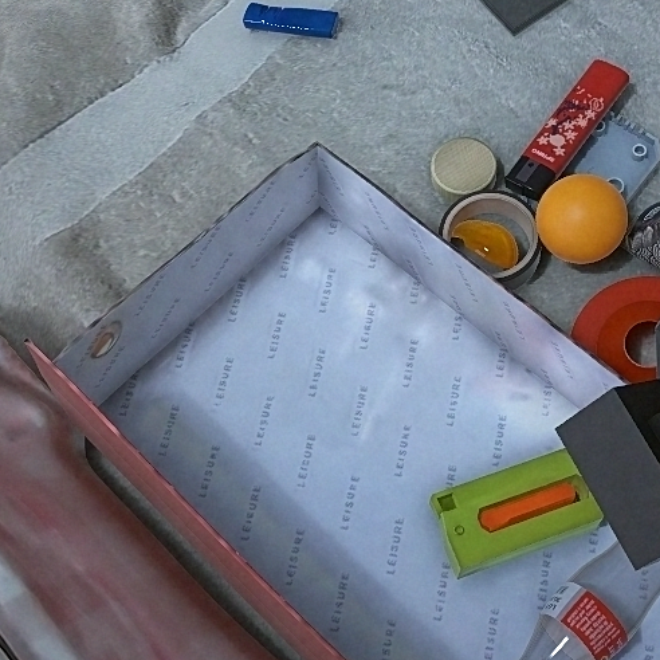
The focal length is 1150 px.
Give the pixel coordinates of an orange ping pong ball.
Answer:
(572, 230)

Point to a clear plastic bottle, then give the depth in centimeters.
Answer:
(625, 597), 45.6 centimeters

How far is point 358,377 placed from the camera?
1.745ft

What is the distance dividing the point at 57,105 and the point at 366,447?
0.252 meters

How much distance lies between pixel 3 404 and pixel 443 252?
202mm

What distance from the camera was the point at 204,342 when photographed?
1.772 ft

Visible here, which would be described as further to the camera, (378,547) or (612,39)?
(612,39)

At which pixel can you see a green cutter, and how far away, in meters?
(505, 527), 0.488 meters

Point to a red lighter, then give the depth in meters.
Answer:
(577, 112), 0.560 meters

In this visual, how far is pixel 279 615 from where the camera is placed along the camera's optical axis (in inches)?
16.43

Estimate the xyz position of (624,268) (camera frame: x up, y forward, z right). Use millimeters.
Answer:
(29, 550, 140)

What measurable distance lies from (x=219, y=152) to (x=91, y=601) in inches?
10.34

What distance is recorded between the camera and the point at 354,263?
558 mm

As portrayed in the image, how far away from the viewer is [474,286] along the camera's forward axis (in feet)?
1.684

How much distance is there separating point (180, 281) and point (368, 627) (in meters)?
0.170

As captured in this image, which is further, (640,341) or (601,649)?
(640,341)

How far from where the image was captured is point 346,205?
0.549 m

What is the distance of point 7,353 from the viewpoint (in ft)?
1.671

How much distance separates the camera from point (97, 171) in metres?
0.593

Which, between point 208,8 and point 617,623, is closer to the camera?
point 617,623

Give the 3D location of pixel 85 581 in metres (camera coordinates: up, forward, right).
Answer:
(-0.092, 0.421, -0.089)

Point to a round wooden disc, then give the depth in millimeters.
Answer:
(451, 177), 561 millimeters
